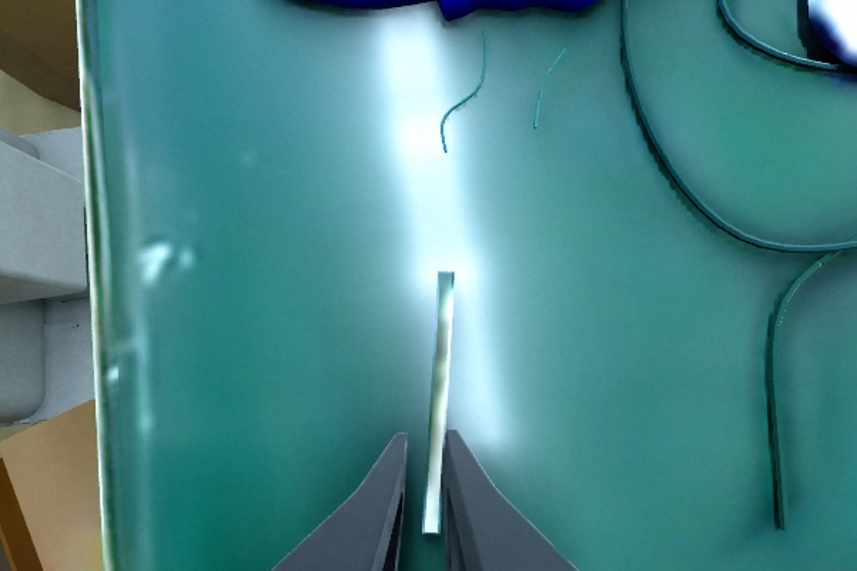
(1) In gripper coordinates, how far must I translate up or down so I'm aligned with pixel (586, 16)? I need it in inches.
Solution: up: 4.9in
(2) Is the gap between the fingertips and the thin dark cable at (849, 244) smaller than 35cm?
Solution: yes
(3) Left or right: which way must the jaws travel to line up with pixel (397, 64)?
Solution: left
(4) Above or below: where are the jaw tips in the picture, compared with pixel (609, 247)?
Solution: below
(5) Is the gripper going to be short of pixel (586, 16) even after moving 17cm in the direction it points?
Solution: no
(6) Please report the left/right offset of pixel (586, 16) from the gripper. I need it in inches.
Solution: right: 2.2in
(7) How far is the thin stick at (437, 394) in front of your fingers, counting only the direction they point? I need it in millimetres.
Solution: 7mm
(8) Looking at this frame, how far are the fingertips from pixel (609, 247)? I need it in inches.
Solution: 3.4in
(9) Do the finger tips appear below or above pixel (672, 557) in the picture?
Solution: above
